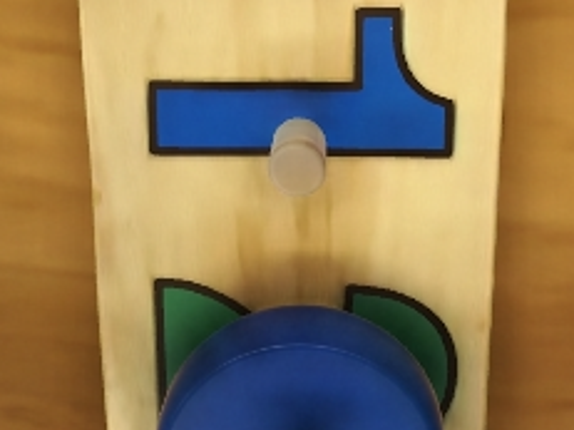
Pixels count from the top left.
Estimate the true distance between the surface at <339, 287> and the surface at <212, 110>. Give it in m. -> Estimated: 0.030 m.
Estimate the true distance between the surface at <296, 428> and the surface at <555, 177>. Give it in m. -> Estimated: 0.051 m.
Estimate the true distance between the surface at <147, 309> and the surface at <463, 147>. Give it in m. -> Estimated: 0.048 m.
